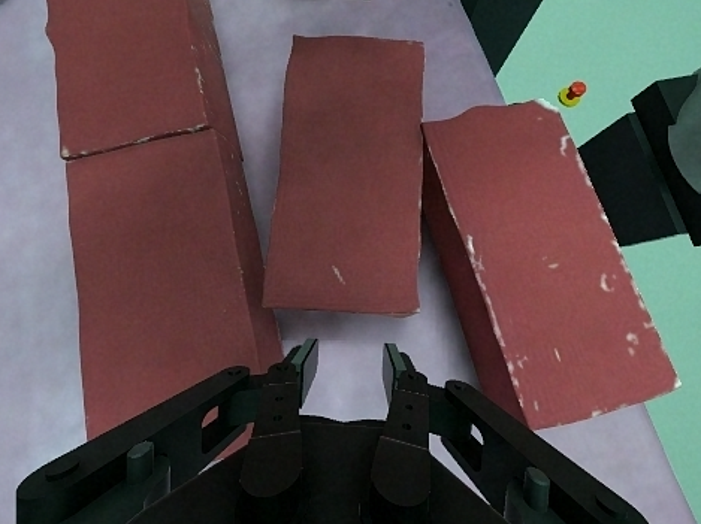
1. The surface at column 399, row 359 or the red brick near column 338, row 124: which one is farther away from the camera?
the red brick near column 338, row 124
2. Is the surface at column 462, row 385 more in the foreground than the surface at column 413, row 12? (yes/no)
yes
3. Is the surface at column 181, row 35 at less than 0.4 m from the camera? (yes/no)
yes
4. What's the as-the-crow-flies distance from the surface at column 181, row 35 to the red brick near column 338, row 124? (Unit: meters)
approx. 0.154 m
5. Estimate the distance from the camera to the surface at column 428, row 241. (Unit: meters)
approx. 0.226 m
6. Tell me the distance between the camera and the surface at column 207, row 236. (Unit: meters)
approx. 0.176 m
